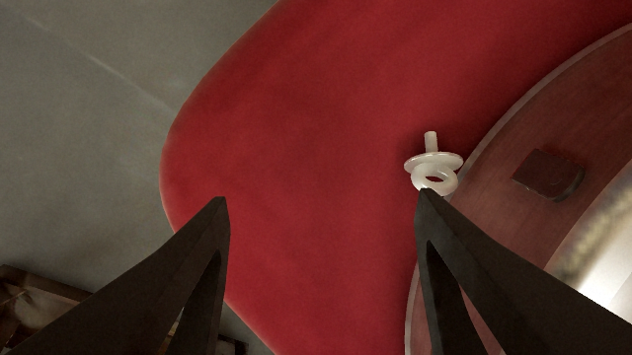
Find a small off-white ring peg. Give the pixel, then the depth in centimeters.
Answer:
[446,160], 20.3 centimeters

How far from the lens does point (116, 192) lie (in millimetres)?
656

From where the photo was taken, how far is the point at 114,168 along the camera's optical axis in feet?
2.124

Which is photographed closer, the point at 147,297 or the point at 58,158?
the point at 147,297

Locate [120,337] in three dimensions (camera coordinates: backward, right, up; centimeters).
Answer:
(-6.7, -2.9, -2.4)

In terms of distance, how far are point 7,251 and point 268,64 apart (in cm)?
65.4

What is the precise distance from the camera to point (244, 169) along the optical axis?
0.218 meters

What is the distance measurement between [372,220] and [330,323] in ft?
0.212

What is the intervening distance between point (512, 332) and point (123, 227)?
2.237ft

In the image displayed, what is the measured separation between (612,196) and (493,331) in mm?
87

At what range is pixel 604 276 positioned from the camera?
13.6 cm

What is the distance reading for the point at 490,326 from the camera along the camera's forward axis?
7.9cm

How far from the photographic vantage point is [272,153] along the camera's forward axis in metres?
0.215

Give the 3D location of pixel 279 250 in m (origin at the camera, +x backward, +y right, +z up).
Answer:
(-0.231, -0.019, -0.038)

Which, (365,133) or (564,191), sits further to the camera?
(365,133)

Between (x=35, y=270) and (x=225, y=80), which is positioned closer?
(x=225, y=80)

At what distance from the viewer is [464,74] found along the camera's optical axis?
212 mm

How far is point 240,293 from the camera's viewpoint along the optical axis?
245 mm
